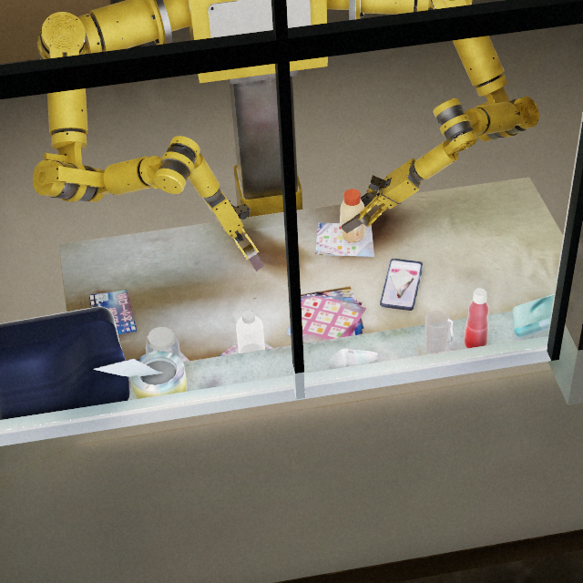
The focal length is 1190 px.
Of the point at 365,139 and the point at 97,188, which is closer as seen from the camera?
the point at 97,188

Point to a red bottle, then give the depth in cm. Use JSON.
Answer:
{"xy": [480, 318], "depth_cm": 234.1}

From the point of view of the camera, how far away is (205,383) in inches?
93.34

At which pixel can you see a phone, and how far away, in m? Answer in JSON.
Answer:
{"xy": [386, 300], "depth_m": 2.742}

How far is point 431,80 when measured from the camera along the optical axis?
469.6 cm

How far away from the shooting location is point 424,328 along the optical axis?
2458 mm

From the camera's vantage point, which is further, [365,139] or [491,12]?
[365,139]

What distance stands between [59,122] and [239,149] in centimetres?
56.9

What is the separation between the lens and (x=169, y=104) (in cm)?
465.1

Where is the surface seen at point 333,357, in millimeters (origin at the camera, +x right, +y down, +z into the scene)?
(85, 132, 2370)

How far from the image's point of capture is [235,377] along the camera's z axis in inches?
93.70

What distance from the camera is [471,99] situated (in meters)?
4.59

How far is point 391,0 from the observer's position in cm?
269.8

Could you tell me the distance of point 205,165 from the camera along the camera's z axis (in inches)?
97.01

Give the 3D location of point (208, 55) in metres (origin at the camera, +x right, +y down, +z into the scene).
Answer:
(-0.121, -0.343, 1.724)

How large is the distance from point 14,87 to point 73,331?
636 mm

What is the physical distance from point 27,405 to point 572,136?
9.016 ft

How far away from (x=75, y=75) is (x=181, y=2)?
1.03 metres

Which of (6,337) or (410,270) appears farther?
(410,270)
